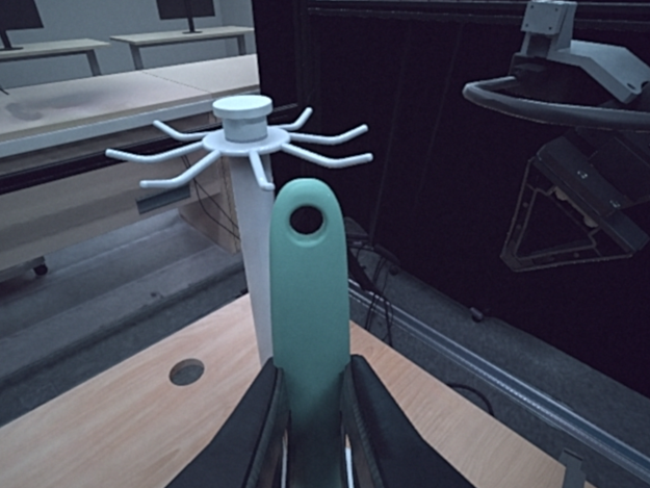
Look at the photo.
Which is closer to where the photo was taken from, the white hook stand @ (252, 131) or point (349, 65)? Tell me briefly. Closer: the white hook stand @ (252, 131)
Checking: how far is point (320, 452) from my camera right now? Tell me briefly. The depth is 95 millimetres.
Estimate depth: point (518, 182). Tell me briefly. About 1245 millimetres.
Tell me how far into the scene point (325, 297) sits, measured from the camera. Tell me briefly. Approximately 82 millimetres.
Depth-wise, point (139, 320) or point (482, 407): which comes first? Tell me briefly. Looks like point (482, 407).
